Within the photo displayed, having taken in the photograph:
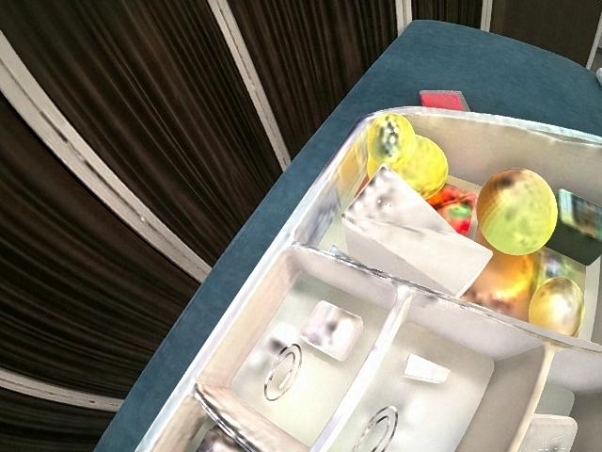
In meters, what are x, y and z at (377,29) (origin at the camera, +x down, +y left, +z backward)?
(-0.575, -0.225, -0.693)

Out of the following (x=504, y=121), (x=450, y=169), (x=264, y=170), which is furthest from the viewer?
(x=264, y=170)

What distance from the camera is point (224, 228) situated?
30.06 inches

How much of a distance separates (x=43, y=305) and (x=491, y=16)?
1.643 meters

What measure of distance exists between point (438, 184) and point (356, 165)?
1.78 inches

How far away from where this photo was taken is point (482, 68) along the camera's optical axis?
0.472 m

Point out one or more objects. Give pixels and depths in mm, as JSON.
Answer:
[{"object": "small white block", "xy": [416, 368], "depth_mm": 85}, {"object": "yellow ball", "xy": [514, 229], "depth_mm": 81}]

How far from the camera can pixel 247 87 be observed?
75.7 centimetres

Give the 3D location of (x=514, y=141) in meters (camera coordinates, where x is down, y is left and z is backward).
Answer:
(-0.036, -0.090, -0.096)

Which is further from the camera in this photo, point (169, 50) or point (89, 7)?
point (169, 50)

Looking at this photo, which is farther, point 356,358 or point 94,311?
point 94,311

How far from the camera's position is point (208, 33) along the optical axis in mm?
567

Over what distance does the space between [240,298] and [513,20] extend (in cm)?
136.1

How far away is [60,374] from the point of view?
448 mm

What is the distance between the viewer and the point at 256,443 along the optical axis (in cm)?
6.7

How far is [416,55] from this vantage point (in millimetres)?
534

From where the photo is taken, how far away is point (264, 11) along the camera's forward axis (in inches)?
23.65

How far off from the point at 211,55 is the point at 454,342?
73.5 centimetres
